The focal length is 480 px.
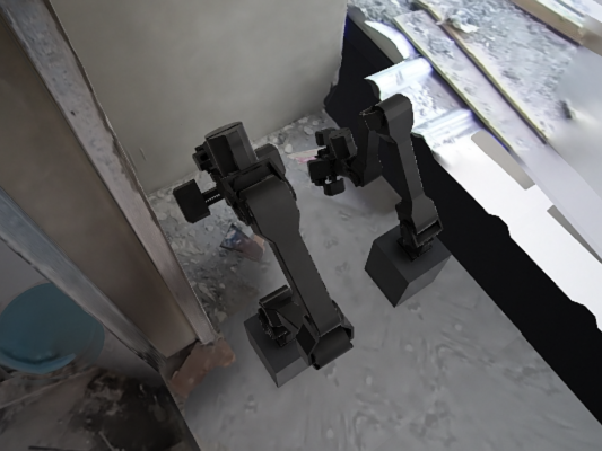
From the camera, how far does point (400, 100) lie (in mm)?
959

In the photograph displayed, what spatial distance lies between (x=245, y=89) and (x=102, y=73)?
1.362ft

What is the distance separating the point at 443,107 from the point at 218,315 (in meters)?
0.804

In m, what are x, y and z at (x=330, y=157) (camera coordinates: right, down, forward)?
(0.079, -0.184, 1.302)

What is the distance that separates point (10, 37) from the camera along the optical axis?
1.380 ft

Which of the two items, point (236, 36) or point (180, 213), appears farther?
point (180, 213)

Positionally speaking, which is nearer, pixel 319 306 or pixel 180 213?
pixel 319 306

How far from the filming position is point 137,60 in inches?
42.98

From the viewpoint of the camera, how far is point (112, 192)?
61.3 centimetres

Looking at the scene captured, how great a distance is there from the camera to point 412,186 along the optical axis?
104.7 centimetres

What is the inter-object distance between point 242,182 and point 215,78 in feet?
2.312

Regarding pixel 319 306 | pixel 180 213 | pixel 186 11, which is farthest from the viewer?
pixel 180 213

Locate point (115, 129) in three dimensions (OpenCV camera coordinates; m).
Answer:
(-0.459, -0.240, 1.211)

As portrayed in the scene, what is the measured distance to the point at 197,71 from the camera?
47.92 inches

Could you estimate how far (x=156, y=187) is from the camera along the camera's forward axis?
4.860 ft

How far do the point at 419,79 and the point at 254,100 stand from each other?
0.476 meters

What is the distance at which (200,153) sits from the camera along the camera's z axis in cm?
73.4
